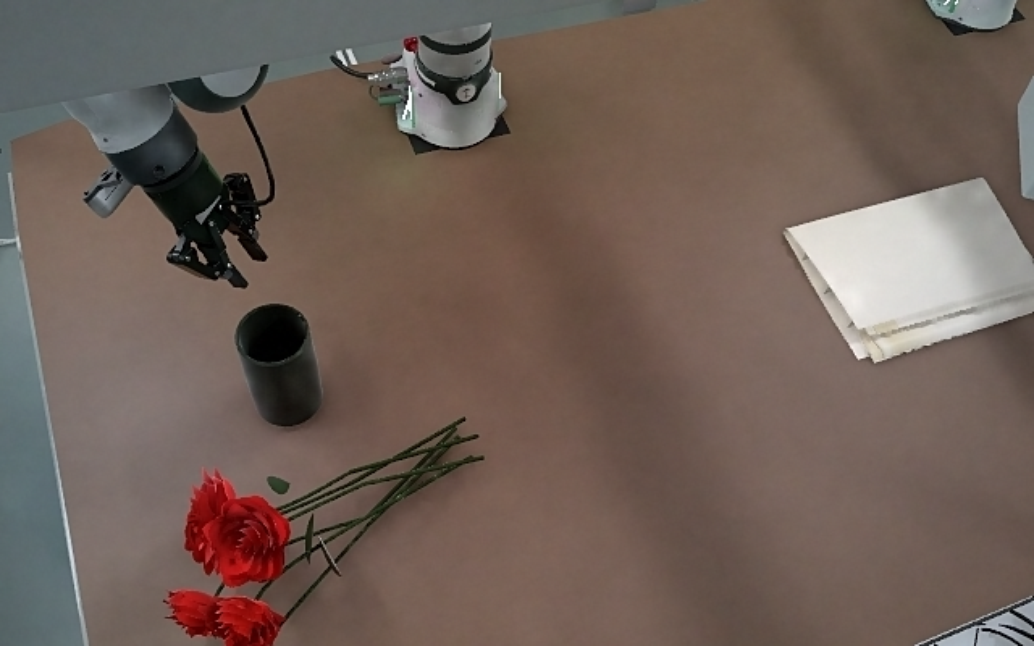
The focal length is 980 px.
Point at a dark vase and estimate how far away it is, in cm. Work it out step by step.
Position in the image: (270, 330)
Edge pixels: (244, 374), (316, 355)
Size in the image = sqrt((316 - 244)^2 + (374 - 355)^2) = 74 px
True size: about 9.2 cm
Distance from the camera = focal length * true size / size in the image = 980 * 9.2 / 74 = 121.8 cm
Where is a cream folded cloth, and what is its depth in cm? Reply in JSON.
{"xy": [910, 280], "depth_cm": 149.8}
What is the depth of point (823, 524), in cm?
130.3
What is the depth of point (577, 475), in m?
1.312
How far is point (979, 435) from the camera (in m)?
1.393
